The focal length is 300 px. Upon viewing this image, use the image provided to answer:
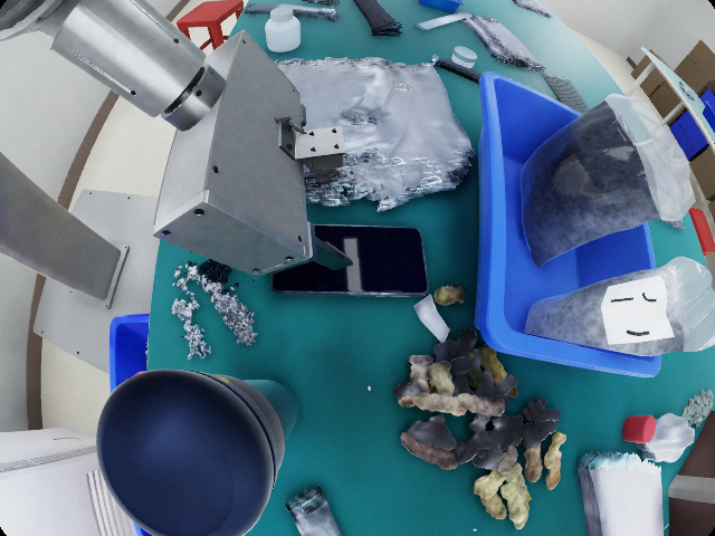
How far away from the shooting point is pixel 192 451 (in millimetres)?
84

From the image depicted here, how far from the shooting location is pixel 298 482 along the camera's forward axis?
25.6cm

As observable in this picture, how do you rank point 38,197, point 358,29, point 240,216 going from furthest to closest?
point 358,29, point 38,197, point 240,216

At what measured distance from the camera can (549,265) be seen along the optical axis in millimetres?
362

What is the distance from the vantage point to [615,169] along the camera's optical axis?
235 mm

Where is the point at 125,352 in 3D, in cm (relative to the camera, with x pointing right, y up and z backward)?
(-41.0, -14.9, -41.5)

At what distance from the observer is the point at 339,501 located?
0.252 m

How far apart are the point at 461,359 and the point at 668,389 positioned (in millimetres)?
486

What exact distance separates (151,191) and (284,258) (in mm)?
1431

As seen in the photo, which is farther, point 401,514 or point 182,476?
point 401,514

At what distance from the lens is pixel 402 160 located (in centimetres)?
35.1

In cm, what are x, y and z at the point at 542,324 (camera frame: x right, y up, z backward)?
(19.6, -6.0, -27.7)

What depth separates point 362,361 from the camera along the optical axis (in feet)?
1.004

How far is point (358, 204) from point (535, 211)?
22.4 centimetres

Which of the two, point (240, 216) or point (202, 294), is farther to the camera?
point (202, 294)

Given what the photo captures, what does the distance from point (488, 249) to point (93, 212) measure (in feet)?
3.512

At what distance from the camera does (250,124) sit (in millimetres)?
154

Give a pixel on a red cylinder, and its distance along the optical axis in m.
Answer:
(632,429), 0.270 m
